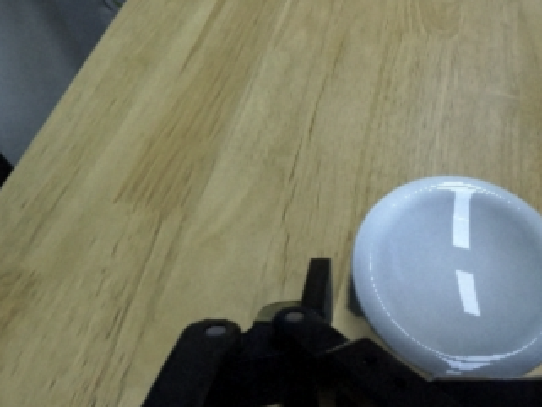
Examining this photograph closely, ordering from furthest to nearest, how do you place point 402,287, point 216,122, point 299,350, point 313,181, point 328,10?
point 328,10 → point 216,122 → point 313,181 → point 402,287 → point 299,350

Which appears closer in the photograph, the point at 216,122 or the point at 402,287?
the point at 402,287

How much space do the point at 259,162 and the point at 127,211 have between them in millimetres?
87

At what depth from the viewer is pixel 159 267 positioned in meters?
0.284

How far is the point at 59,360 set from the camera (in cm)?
26.1

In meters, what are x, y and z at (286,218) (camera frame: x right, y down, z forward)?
(0.011, 0.010, 0.293)

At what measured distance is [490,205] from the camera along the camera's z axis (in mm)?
141

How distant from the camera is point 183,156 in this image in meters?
0.326

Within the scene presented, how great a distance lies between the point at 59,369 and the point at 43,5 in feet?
3.599

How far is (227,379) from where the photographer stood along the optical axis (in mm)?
110

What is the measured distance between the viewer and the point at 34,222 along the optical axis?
309 millimetres

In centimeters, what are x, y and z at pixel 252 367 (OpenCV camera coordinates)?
(-0.4, 3.9, 11.0)

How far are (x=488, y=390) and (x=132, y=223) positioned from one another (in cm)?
25.2

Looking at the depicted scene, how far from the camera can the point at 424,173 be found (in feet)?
0.988

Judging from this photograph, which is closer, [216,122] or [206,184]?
[206,184]

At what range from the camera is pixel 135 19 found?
405 mm

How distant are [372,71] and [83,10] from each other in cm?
88.1

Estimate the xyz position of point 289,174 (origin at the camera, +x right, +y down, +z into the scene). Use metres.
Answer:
(0.014, -0.019, 0.311)

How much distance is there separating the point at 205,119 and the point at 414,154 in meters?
0.149

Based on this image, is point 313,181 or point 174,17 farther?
point 174,17

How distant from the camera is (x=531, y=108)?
32.3cm

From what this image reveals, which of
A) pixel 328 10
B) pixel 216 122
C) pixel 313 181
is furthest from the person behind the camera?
pixel 328 10

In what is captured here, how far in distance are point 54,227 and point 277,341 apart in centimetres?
23.3
